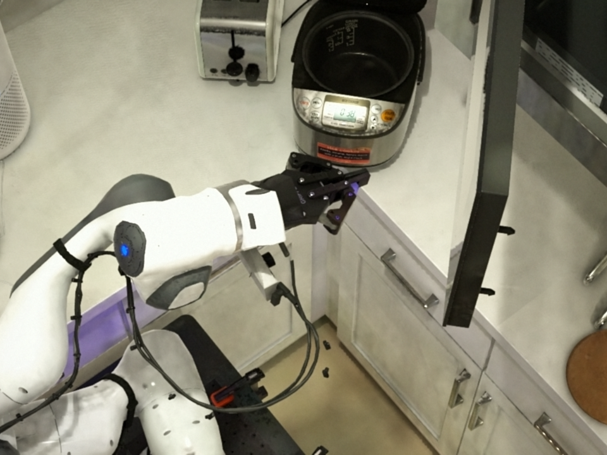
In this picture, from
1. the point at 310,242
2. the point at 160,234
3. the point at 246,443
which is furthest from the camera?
the point at 310,242

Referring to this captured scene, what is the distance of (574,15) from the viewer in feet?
5.617

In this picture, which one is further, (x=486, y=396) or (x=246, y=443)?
(x=486, y=396)

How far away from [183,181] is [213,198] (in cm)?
86.0

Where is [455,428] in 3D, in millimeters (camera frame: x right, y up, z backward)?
(341, -451, -2689)

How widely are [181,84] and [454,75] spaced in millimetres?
555

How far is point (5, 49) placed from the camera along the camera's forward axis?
2.176m

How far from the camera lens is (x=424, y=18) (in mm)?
2519

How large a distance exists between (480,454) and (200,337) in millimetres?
721

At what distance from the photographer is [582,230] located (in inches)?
88.82

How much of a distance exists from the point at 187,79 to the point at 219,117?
0.381 feet

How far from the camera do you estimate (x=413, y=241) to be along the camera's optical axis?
88.41 inches

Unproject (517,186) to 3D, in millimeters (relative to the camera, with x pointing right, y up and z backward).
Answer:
(412, 78, -2306)

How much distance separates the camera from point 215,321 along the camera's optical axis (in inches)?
104.46

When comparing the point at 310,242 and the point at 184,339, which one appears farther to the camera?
the point at 310,242

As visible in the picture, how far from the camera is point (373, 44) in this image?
2.372 metres

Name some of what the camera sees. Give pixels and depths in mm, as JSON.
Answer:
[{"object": "round trivet", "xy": [606, 379], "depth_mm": 2093}, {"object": "door", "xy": [481, 116], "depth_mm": 1302}]

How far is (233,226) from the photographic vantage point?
57.46 inches
